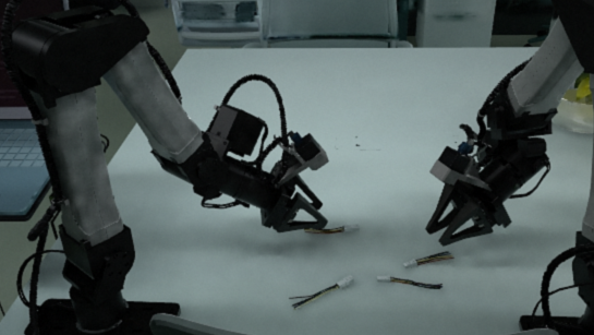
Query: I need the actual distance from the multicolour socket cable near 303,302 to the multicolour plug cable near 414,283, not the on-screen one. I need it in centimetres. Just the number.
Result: 16.8
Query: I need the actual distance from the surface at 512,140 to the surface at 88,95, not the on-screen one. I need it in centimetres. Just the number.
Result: 63.1
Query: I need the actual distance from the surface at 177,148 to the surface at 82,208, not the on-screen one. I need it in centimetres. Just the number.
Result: 14.0
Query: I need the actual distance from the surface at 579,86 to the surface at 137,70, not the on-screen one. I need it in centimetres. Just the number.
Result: 82.5
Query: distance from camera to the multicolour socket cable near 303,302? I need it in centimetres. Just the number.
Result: 80.7
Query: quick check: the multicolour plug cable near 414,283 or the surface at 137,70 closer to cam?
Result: surface at 137,70
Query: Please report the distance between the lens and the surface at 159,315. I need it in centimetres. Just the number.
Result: 58.9
